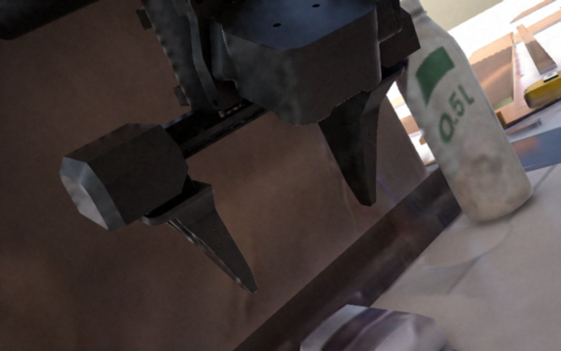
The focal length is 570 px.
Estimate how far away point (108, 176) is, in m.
0.216
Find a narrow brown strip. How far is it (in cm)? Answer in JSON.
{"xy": [529, 39], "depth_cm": 142.8}
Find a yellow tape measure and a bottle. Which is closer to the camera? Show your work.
Yellow tape measure: at (551, 85), depth ≈ 76.1 cm
Bottle: at (445, 77), depth ≈ 46.1 cm
Compare the depths: 46.1 < 76.1
Closer to the camera: bottle
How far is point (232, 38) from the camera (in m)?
0.213
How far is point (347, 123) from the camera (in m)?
0.307
